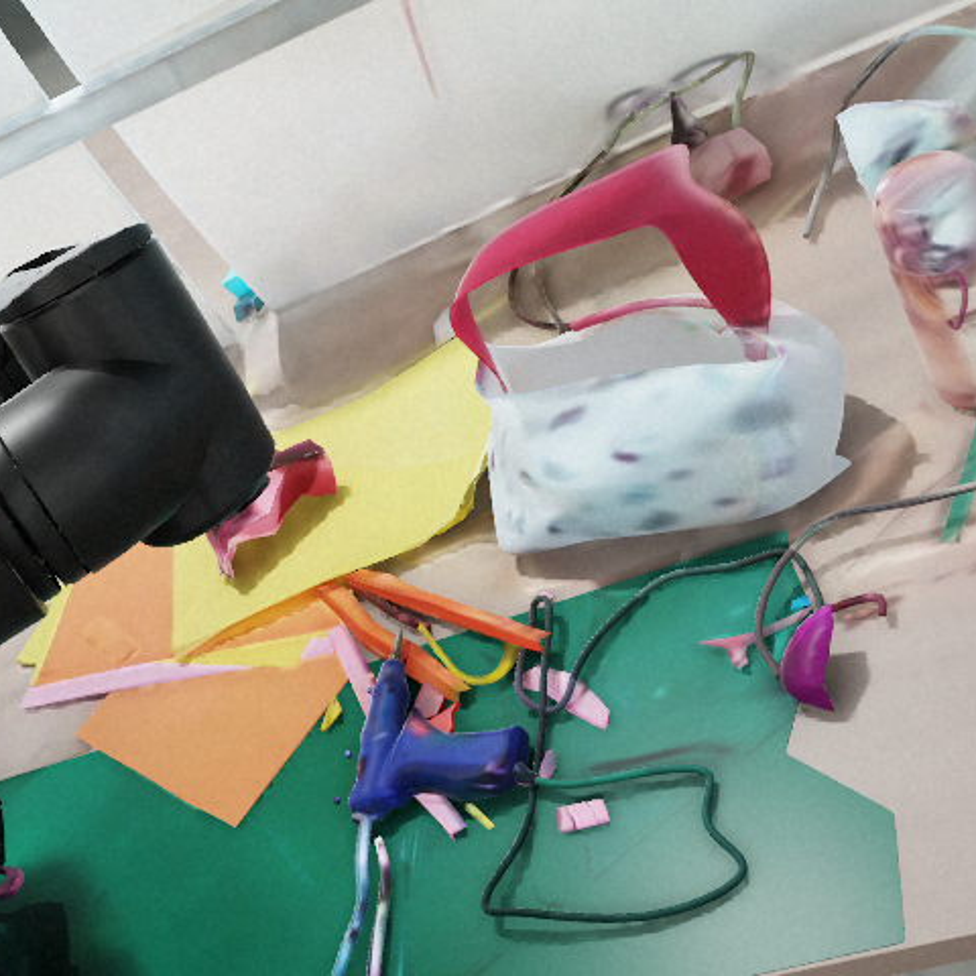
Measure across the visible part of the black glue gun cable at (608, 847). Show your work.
Actual span ≈ 12.9 cm
Opposite edges: (506, 857), (723, 836)
Apparent span = √((723 - 506)² + (857 - 836)²) = 218 px
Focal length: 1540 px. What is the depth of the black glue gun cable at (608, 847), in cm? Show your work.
Depth = focal length · actual span / apparent span = 1540 · 12.9 / 218 = 91.1 cm
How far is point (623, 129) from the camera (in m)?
1.302
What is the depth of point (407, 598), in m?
1.069
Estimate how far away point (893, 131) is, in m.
1.080
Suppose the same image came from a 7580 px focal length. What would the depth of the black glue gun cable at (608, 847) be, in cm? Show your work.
Depth = focal length · actual span / apparent span = 7580 · 12.9 / 218 = 448.5 cm
